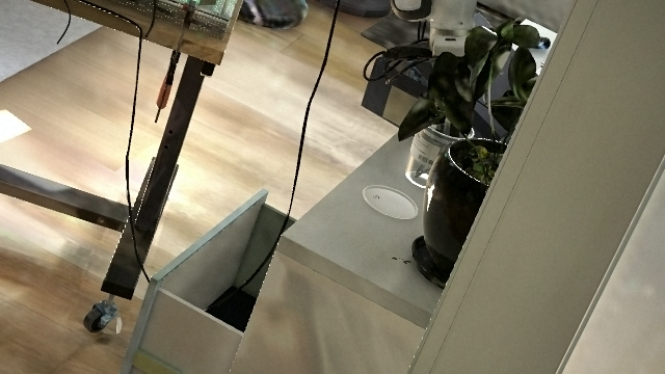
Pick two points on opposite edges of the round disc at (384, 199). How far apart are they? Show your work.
Real size ≈ 11.5 cm
Endpoints: (362, 192), (417, 211)
Apparent size = √((417 − 362)² + (211 − 192)²) = 58 px
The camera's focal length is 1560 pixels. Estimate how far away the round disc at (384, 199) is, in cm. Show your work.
Depth = focal length × real size ÷ apparent size = 1560 × 11.5 ÷ 58 = 309.3 cm
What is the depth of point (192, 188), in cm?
409.2
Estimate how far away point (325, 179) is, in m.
4.388
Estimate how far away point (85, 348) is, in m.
3.347
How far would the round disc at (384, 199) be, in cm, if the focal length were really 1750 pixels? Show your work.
Depth = focal length × real size ÷ apparent size = 1750 × 11.5 ÷ 58 = 347.0 cm
